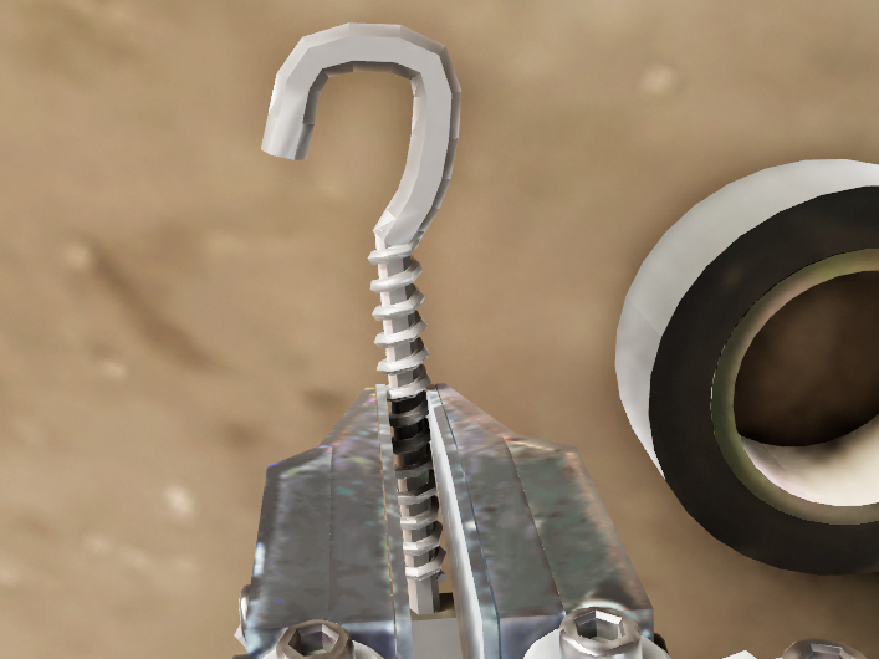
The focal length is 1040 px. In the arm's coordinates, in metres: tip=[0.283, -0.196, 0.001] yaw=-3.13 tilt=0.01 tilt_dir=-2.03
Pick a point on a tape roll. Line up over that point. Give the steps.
Tape roll: at (816, 524)
Where the gripper would land: (394, 332)
Offset right in the picture ≈ 0.058 m
Offset up in the picture ≈ -0.028 m
Picture right, in the arm's axes = (cos(yaw), sin(yaw)) = (cos(-3.13), sin(-3.13)) = (-1.000, -0.012)
Picture up, in the arm's axes = (-sin(yaw), cos(yaw)) = (0.012, -1.000)
Move = offset right × picture right + offset up × picture up = 0.058 × (-1.000, -0.012) + (-0.028) × (0.012, -1.000) = (-0.058, 0.027) m
New position = tip + move = (0.283, -0.196) + (-0.058, 0.027) = (0.225, -0.169) m
Length of the move = √((-0.058)² + 0.027²) = 0.064 m
Lined up before moving (within 0.02 m)? 0.064 ≥ 0.02, so no
